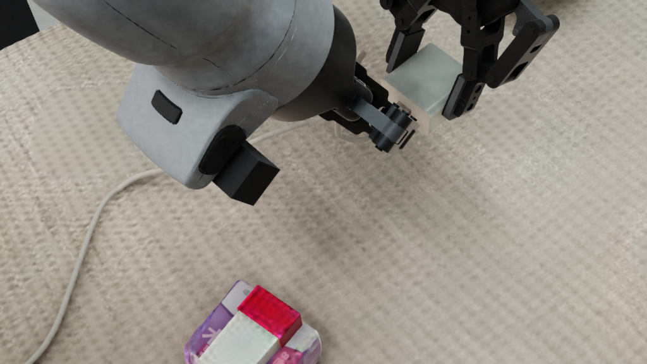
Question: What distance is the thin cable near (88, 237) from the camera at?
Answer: 76.5 cm.

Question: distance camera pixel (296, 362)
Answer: 65.8 cm.

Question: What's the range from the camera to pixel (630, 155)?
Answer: 79.0 cm.

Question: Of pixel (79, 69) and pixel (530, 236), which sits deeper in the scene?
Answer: Pixel (79, 69).

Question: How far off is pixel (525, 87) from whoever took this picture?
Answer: 83.4 cm.

